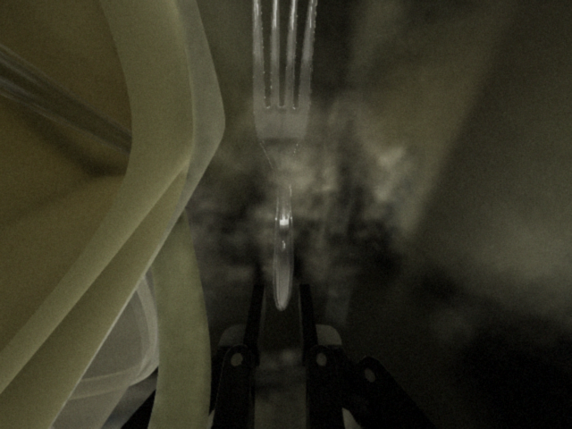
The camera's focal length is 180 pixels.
- distance the surface at (x=397, y=203) and the clear fork seen at (x=281, y=140)
(in mm)
- 65 millimetres
- The clear fork seen at (x=281, y=140) is how far from the camera, in mm?
- 85 millimetres
- Estimate depth: the surface at (x=250, y=81). (in mm)
- 74 millimetres
